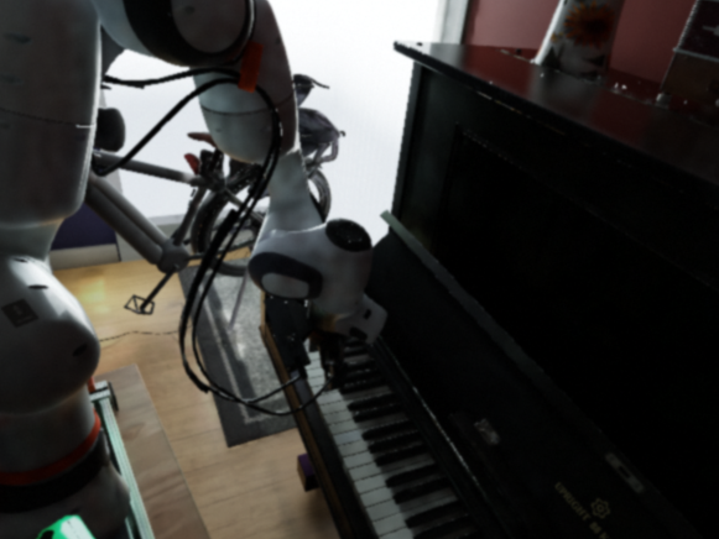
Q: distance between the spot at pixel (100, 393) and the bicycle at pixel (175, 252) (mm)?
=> 1292 millimeters
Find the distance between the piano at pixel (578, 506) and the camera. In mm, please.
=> 636 millimeters
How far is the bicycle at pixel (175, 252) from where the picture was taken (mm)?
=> 2079 millimeters
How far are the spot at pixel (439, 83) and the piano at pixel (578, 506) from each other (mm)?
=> 746 millimeters
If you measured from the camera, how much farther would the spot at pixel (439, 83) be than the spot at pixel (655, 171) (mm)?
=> 434 millimeters
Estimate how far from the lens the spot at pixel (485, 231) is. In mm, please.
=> 901 millimeters
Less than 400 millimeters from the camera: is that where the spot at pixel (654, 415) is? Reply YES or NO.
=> NO
